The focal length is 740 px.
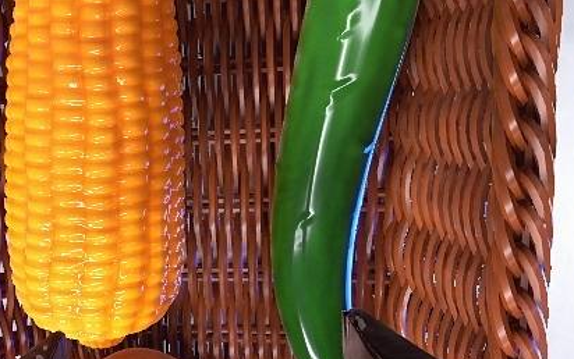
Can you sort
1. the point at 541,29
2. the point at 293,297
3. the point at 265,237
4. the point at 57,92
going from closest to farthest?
1. the point at 541,29
2. the point at 57,92
3. the point at 293,297
4. the point at 265,237

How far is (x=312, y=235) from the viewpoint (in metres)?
0.208

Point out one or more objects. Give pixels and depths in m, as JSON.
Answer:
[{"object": "green vegetable", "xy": [350, 64], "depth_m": 0.193}, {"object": "corn cob", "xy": [107, 188], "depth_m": 0.192}]

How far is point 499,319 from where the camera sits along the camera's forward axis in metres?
0.176

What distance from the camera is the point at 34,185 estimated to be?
0.632ft

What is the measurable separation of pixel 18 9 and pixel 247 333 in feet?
0.406

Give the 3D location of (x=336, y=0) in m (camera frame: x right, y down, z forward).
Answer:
(0.012, -0.045, 0.188)

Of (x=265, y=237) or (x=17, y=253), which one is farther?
(x=265, y=237)

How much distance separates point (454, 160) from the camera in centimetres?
19.9

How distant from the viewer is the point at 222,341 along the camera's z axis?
24.9cm

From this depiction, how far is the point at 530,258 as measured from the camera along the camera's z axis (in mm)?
172

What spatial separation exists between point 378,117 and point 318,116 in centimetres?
1.7

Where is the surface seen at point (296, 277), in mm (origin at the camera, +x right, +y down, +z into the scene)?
(2, 28, 213)

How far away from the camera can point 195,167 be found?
237 mm

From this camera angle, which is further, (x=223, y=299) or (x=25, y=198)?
(x=223, y=299)

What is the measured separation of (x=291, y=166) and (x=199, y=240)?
0.171ft

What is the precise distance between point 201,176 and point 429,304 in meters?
0.080

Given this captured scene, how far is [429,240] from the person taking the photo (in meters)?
0.213
